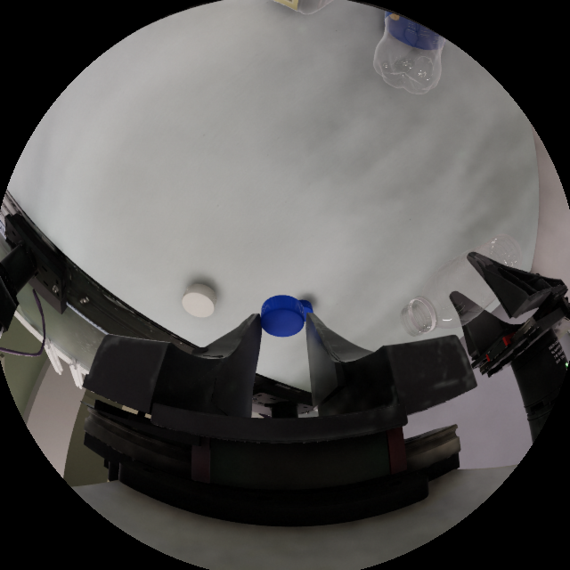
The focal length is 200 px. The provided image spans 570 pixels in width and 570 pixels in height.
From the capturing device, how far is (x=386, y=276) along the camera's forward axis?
0.239 m

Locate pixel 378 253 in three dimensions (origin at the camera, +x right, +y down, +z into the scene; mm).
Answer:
(109, -37, 218)

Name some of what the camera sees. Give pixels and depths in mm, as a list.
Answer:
- clear bottle without label [452, 280]: 124 mm
- white bottle cap [201, 295]: 218 mm

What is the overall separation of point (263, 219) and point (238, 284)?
0.275ft

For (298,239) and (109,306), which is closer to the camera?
(298,239)

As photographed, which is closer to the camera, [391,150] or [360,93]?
[360,93]

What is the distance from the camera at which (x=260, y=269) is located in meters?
0.221

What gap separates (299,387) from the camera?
42.1 cm

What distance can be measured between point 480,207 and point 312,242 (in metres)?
0.257

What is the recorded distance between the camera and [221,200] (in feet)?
0.562

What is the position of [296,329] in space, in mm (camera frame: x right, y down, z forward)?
(8, 31, 137)

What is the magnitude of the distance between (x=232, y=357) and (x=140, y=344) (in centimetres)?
4.6

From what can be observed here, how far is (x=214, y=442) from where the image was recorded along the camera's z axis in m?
0.022

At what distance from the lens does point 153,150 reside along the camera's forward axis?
5.15 inches

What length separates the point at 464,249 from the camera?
21.9 cm

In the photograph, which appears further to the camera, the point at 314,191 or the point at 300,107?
the point at 314,191

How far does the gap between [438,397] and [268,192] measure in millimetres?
184

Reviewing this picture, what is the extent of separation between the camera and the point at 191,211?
0.174m
